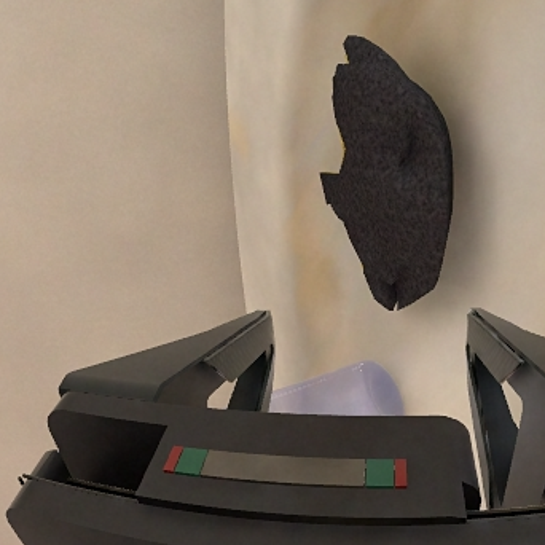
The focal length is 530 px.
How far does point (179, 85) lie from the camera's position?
22.61 inches

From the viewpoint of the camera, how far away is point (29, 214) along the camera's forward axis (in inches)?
22.35

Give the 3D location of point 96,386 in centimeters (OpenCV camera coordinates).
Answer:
(-3.2, 2.1, 9.0)

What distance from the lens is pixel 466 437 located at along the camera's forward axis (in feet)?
0.237

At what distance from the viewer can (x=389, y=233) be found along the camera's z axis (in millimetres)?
263

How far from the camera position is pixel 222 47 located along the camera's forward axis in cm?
57.3

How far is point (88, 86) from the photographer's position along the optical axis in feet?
1.761

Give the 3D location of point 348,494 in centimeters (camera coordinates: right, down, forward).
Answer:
(0.9, 2.9, 6.4)

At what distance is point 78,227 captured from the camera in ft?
1.958

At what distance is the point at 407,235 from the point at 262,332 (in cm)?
13.5

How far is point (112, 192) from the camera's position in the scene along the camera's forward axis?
59.6cm

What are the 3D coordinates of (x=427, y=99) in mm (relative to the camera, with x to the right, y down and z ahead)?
(71, -81, 227)

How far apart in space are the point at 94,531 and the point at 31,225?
57.8cm

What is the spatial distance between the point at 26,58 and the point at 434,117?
469 mm

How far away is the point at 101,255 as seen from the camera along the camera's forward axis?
0.621 meters
